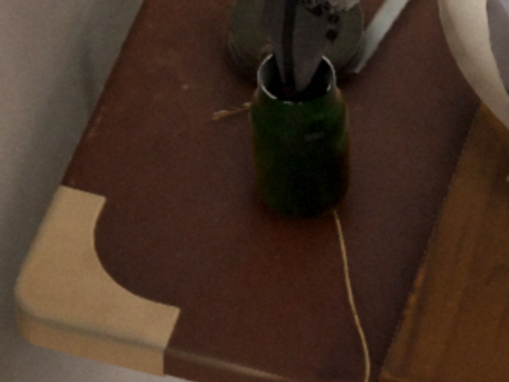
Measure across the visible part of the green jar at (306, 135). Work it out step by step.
Real size ≈ 4.6 cm
Opposite edges: (251, 138), (348, 133)
Size in the image = √((348 - 251)² + (138 - 133)²) = 97 px
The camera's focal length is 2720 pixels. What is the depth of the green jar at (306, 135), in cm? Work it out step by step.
Distance from the camera = focal length × real size / size in the image = 2720 × 4.6 / 97 = 129.0 cm
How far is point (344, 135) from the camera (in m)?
1.29
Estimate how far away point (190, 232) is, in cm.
131.5
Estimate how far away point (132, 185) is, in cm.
133.3
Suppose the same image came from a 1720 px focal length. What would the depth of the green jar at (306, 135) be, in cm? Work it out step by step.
Distance from the camera = focal length × real size / size in the image = 1720 × 4.6 / 97 = 81.6 cm
